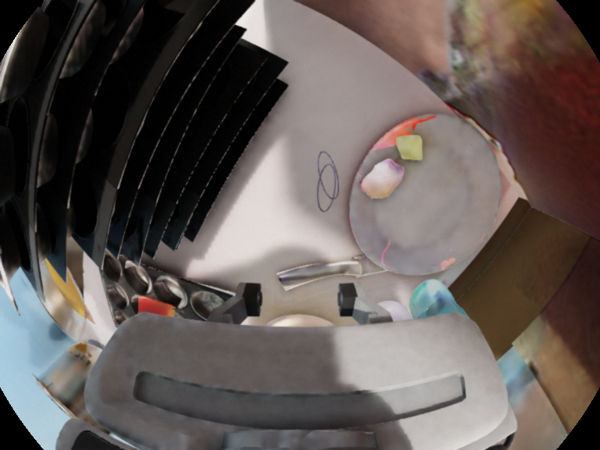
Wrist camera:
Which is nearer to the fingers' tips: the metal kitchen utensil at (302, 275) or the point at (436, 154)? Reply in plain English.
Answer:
The metal kitchen utensil is the closer one.
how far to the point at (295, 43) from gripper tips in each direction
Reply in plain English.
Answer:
0.6 cm to the left, 22.5 cm up and 19.4 cm forward, gripper frame.
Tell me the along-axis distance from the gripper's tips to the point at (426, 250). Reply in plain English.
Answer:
14.0 cm.
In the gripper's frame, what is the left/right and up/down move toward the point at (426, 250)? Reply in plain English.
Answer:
In the tool frame, pointing the fingers straight at the point at (426, 250) calls for a shift of 18.7 cm to the right and 5.4 cm down.
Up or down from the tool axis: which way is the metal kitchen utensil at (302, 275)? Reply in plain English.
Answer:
To aim directly at the metal kitchen utensil at (302, 275), the end effector must shift, in its own frame, down.
